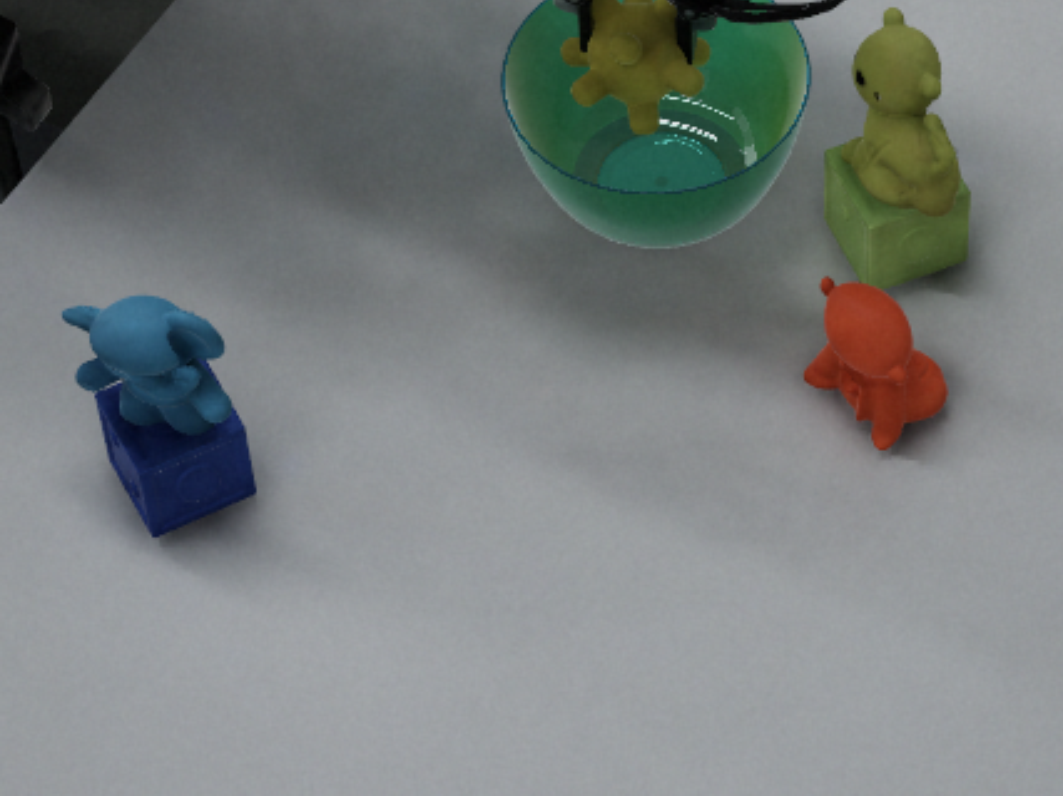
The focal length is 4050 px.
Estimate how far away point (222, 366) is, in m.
1.966
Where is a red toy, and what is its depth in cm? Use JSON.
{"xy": [909, 379], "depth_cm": 192.3}
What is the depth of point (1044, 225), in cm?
201.9
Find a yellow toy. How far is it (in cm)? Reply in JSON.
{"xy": [897, 133], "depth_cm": 193.9}
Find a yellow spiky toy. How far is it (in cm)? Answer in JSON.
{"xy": [646, 28], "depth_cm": 194.7}
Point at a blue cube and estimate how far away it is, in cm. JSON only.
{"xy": [215, 478], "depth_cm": 189.2}
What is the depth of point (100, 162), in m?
2.048
